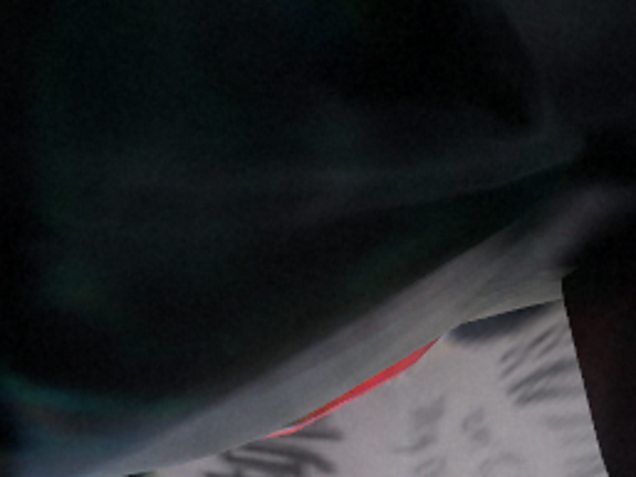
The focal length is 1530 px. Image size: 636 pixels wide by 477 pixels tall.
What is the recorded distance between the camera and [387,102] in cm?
6.8

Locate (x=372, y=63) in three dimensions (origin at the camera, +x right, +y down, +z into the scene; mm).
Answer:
(2, -8, 67)

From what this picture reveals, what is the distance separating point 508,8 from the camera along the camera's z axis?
0.225 feet

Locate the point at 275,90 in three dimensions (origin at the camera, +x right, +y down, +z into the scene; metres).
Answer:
(-0.002, -0.006, 0.066)

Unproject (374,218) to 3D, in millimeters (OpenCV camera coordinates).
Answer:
(3, -1, 72)

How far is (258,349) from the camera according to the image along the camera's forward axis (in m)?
0.078

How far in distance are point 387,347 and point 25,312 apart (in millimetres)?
30

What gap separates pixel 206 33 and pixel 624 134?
23 millimetres

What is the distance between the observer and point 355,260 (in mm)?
74

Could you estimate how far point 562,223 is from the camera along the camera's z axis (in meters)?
0.090

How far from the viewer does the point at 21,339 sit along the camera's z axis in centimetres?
7.4

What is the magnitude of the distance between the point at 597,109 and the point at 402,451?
79mm

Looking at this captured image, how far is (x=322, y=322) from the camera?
7.8 cm

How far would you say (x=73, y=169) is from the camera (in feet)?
0.219

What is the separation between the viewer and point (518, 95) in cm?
7.1
